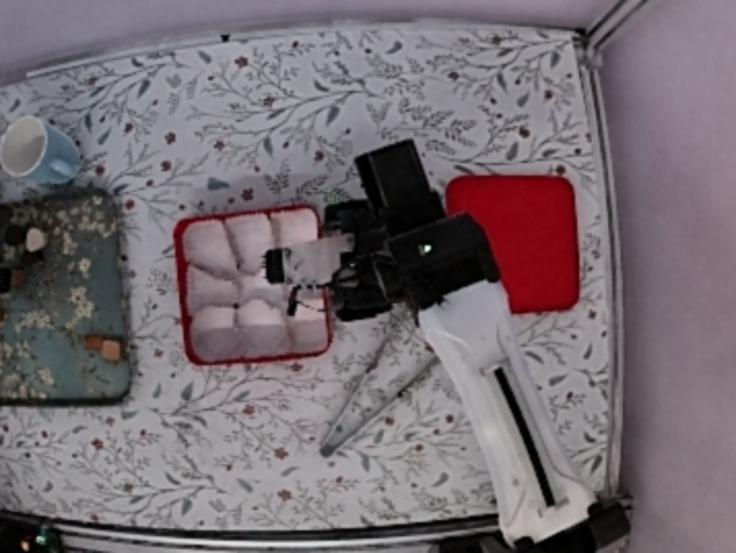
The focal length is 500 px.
Operator: what depth is the blue mug at (50, 164) at
Report lengths in centimetres. No need to be exact. Spell it out.
Robot: Fifty-four centimetres.
Operator: How far is the surface at (471, 102) from me, looking through this camera? Report lengths in centimetres. No need to be exact. Spell it out.
Robot: Sixty-six centimetres.
Operator: Find the depth of the red square box at (190, 353). Report lengths in centimetres. No need to be exact. Spell it out.
Robot: Sixty centimetres.
Operator: From this vantage point, how far off is the floral tray at (58, 308)? Report lengths in centimetres. No need to be exact. Spell it out.
Robot: Sixty-two centimetres.
Operator: Is the surface at (685, 551) nearer than 30 centimetres to the camera or not? True or false?
Robot: False.
Operator: I want to know how far the surface at (283, 149) is from the camera. Report lengths in centimetres. No need to be exact. Spell it out.
Robot: Sixty-five centimetres.
Operator: how far the blue mug at (50, 164) from the floral tray at (58, 308)
Report lengths in centimetres. No need to be exact. Spell it out.
Robot: Twenty-one centimetres.
Operator: How far does the camera sit from the surface at (598, 372)? Report lengths in centimetres. No need to be exact. Spell it out.
Robot: Sixty-six centimetres.
